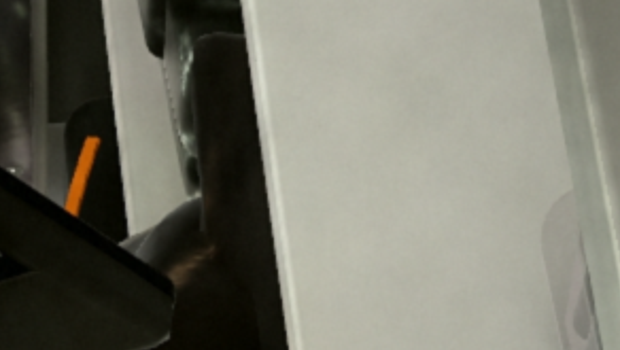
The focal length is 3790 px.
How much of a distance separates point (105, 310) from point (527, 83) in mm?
439

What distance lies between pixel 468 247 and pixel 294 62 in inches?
2.28

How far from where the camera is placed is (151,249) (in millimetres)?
1159

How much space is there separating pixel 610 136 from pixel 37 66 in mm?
1258

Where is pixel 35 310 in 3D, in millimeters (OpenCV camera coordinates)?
(-28, 14, 391)

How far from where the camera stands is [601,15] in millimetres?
451

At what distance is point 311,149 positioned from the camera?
812 mm

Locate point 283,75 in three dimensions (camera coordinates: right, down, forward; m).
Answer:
(-0.006, -0.022, 0.820)

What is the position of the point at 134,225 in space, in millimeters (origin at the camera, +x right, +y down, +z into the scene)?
(-59, 17, 1287)

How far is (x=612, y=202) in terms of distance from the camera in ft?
1.439

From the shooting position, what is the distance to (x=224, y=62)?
3.794 feet

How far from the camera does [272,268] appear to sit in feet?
3.628

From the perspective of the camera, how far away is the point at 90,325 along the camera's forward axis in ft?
1.292

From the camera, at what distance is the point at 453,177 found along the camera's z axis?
81.0 centimetres

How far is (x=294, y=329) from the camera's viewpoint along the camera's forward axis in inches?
31.15
